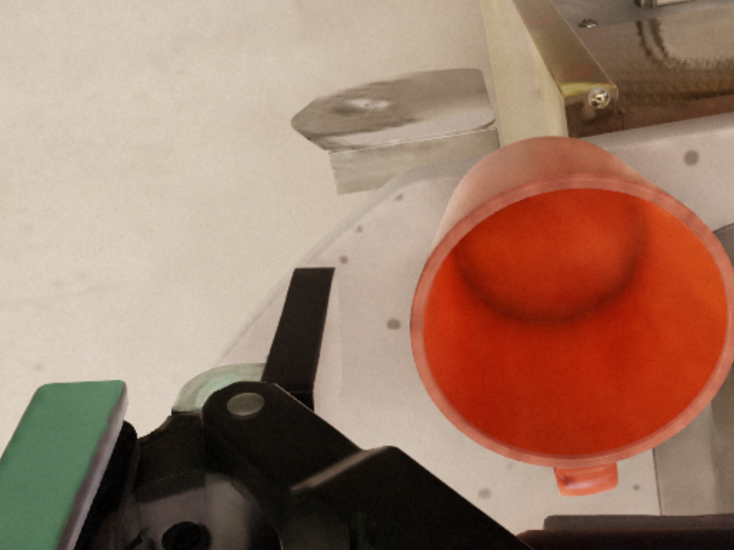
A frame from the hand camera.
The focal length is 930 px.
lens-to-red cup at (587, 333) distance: 0.201 m
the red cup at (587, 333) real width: 0.060 m
